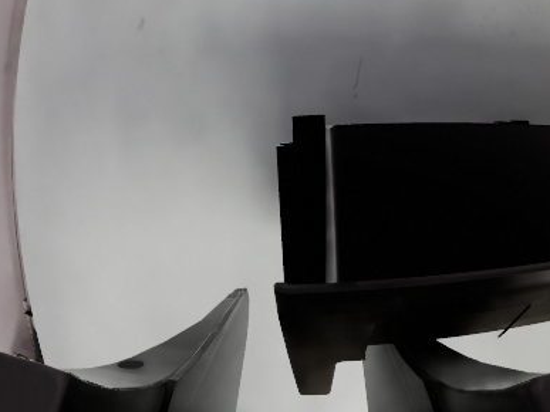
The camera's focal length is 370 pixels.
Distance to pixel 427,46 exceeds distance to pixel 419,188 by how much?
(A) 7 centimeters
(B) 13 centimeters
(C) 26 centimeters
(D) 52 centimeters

(B) 13 centimeters

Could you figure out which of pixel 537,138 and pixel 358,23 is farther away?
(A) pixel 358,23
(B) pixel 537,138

(A) pixel 358,23

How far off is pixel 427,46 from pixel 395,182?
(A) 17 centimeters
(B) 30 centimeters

(A) 17 centimeters

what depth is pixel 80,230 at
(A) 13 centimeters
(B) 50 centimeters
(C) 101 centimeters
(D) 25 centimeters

(D) 25 centimeters

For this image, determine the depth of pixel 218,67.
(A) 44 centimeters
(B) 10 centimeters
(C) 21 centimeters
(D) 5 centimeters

(C) 21 centimeters

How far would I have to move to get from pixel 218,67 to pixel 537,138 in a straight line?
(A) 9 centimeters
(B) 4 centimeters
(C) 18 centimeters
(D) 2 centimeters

(C) 18 centimeters

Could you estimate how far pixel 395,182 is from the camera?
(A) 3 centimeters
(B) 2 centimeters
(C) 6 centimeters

(C) 6 centimeters

